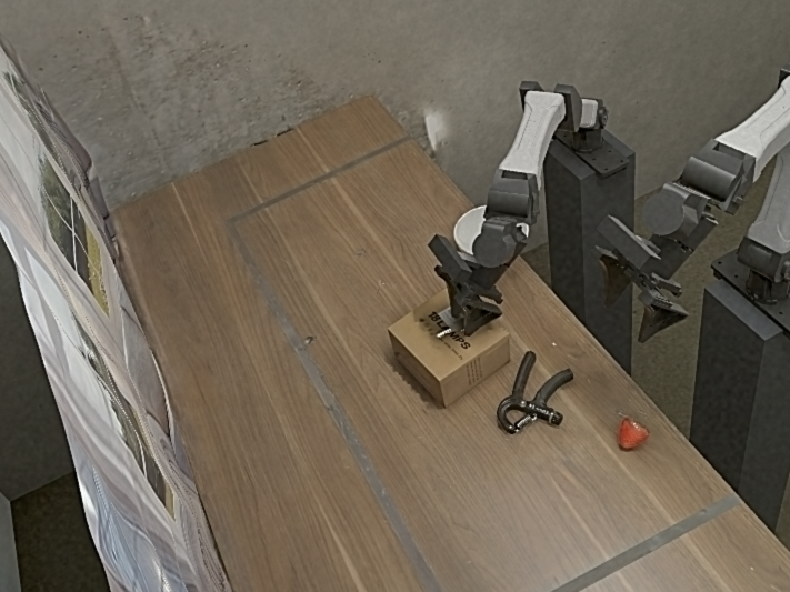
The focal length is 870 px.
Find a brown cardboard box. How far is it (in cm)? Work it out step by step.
Position in the image: (438, 357)
Edges: (422, 303), (480, 383)
Size in pixels = sqrt((480 - 422)^2 + (383 - 303)^2) = 99 px
Actual size ≈ 17.1 cm
Depth = focal length * actual size / size in pixels = 870 * 17.1 / 99 = 150.3 cm
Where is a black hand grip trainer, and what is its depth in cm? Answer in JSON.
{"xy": [529, 408], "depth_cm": 146.1}
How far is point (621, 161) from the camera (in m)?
1.846
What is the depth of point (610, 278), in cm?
128.9
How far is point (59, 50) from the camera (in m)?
1.888
